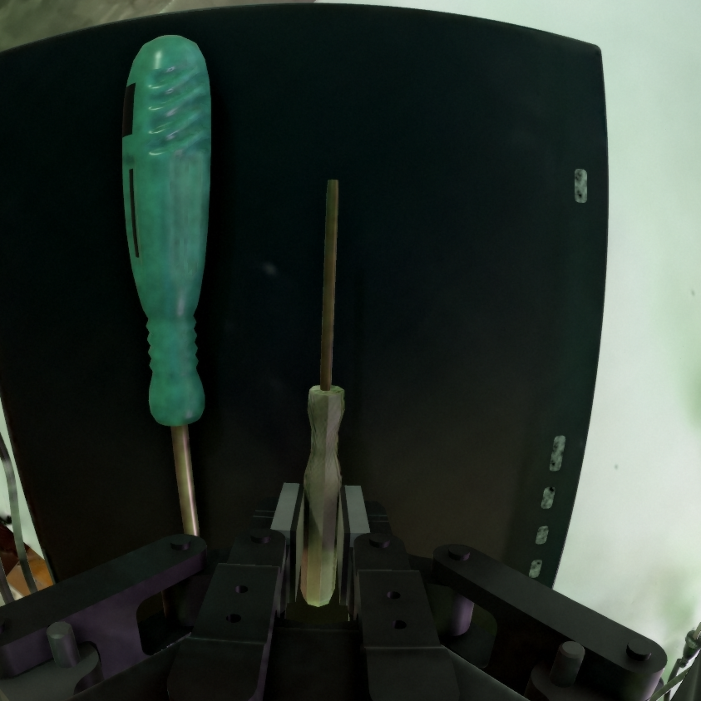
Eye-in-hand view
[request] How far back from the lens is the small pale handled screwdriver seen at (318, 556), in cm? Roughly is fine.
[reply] Close to 15 cm.
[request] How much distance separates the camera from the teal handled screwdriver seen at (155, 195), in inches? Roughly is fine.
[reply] Its depth is about 5 in.
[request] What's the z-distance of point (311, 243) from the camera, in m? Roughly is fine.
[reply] The depth is 0.16 m.
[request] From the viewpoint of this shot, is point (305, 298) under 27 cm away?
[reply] yes
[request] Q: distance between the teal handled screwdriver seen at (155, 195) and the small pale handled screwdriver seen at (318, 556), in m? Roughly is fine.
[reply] About 0.12 m.
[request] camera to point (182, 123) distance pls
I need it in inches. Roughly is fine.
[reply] Roughly 5 in from the viewpoint.
